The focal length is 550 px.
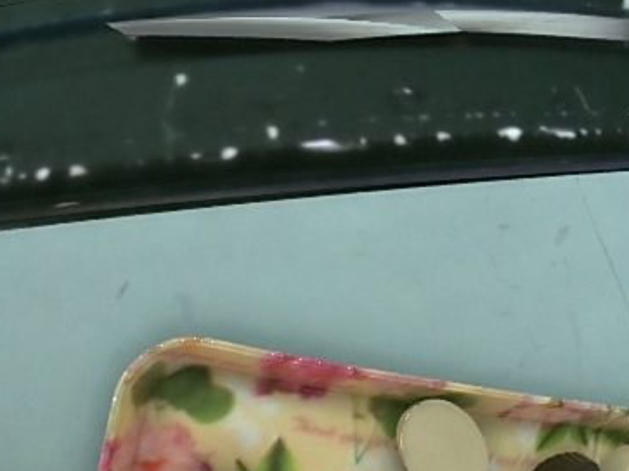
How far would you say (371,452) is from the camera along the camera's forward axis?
180 millimetres

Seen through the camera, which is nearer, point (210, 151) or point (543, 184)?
point (210, 151)

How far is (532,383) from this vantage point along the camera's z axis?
198 millimetres

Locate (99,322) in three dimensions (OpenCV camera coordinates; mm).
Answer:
(-73, 30, 177)

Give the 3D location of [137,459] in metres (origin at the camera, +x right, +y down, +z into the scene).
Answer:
(-0.057, 0.075, 0.166)

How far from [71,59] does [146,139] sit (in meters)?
0.045

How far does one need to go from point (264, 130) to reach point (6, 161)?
0.095 metres

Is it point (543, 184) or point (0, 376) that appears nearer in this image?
point (0, 376)

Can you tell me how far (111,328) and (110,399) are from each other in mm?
25

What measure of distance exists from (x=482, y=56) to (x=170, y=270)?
0.491 ft

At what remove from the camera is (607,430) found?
0.195 meters

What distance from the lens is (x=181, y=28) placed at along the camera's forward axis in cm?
19.3

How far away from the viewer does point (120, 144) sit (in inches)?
7.26

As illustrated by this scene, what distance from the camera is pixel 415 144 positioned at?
0.201 m

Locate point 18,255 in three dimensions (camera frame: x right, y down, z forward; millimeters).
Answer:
(-104, 7, 175)

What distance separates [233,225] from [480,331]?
0.099 meters

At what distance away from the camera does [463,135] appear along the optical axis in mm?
205

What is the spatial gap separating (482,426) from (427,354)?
0.113 feet

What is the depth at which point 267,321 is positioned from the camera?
7.33 inches

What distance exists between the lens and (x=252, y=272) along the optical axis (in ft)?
0.616
